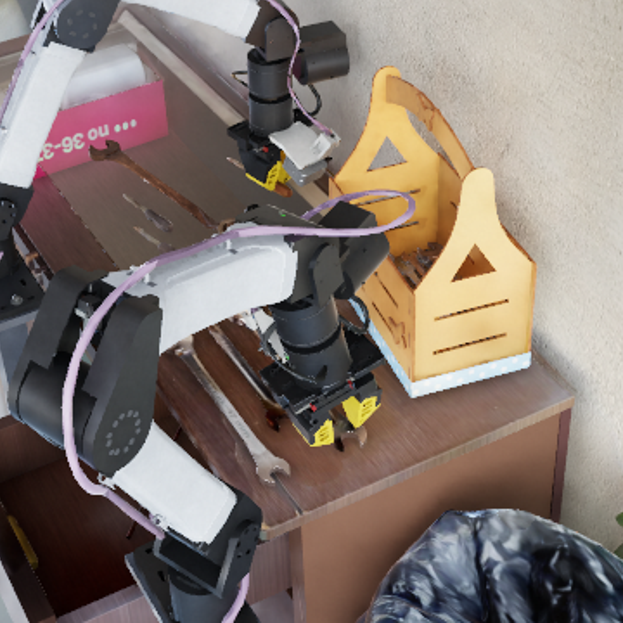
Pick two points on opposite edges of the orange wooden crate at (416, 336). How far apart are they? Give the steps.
Physical size ~ 35.0 cm
Opposite edges: (372, 86), (483, 378)
Apparent size = sqrt((483 - 372)**2 + (378 - 86)**2) = 312 px
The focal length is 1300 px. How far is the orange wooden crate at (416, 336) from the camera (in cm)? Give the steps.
Distance = focal length * physical size / apparent size = 1300 * 35.0 / 312 = 145.8 cm
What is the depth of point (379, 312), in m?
1.47
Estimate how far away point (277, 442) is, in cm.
139.3
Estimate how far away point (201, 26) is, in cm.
218.0
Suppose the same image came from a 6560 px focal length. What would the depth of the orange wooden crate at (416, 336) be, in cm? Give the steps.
Distance = focal length * physical size / apparent size = 6560 * 35.0 / 312 = 735.9 cm
